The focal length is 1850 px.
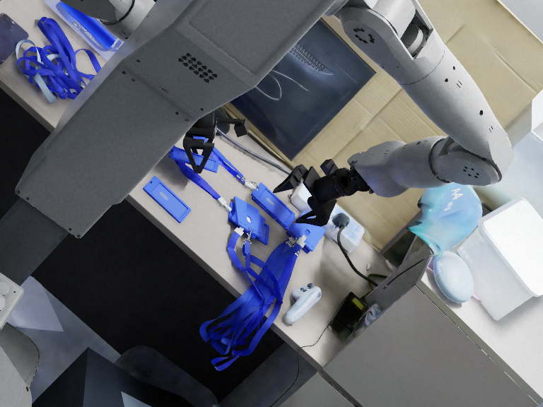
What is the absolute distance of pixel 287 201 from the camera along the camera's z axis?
4308 millimetres

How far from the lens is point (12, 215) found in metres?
3.725

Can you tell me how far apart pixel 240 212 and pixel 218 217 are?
5.6cm

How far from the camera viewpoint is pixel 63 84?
3.994m

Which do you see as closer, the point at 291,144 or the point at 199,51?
the point at 199,51

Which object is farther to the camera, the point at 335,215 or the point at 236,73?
the point at 335,215

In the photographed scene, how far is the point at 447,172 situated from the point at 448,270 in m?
0.217

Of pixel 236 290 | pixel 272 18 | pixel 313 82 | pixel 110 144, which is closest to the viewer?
pixel 272 18

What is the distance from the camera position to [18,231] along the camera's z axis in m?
3.744

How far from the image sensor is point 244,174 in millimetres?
4267

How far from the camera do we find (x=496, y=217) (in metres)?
3.969

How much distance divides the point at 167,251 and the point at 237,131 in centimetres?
69.7

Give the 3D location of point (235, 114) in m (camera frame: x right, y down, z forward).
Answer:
(-0.084, -0.211, 4.373)

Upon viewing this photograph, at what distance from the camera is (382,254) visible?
4.489 m

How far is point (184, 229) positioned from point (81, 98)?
474mm

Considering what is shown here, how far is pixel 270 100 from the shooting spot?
13.926ft

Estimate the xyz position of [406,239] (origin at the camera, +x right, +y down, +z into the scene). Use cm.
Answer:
(32.1, 8.6, 439.6)

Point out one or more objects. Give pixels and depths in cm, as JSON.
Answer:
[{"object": "black power adapter", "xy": [354, 307], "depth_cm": 413.2}, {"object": "blue card holders", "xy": [282, 209], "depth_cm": 425.6}, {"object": "blue lanyard", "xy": [239, 231], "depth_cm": 406.0}]
